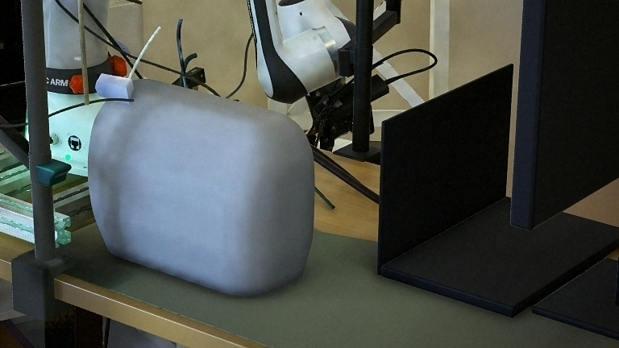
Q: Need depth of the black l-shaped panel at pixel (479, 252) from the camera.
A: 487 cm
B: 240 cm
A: B
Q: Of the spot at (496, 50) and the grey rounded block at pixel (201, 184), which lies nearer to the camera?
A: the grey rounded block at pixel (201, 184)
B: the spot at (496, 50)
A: A
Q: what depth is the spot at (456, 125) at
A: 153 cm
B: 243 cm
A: B
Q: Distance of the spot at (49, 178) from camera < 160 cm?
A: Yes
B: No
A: B
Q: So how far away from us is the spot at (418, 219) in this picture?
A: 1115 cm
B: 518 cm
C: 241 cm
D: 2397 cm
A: C
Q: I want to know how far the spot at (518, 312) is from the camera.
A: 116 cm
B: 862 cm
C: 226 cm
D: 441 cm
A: C
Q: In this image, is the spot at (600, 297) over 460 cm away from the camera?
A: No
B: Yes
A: A
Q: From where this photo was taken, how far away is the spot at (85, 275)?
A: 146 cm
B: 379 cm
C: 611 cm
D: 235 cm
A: D
